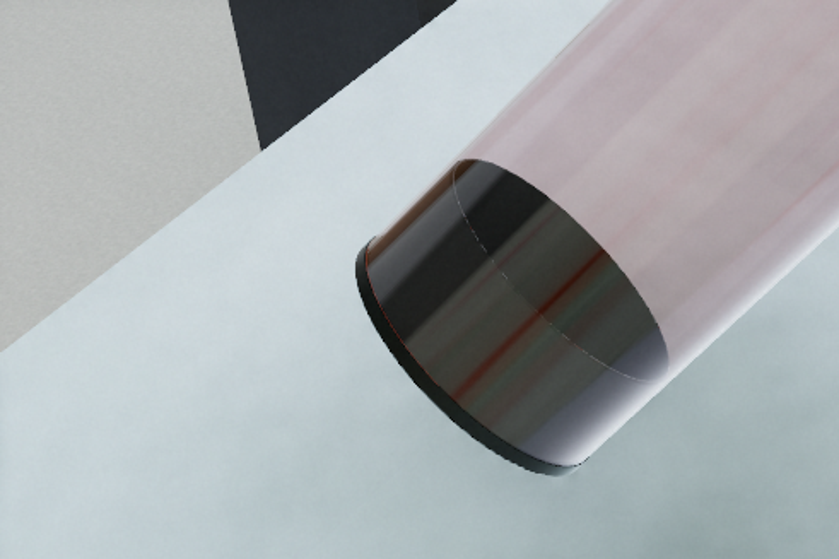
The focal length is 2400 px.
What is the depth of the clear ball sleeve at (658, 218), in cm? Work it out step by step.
Actual size: about 4.4 cm
Edge pixels: (530, 80), (744, 311)
Size in pixels = sqrt((744 - 530)^2 + (311 - 80)^2) = 315 px
Depth = focal length * actual size / size in pixels = 2400 * 4.4 / 315 = 33.5 cm
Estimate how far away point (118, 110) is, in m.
1.759
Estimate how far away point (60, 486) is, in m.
0.395
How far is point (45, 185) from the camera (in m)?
1.697
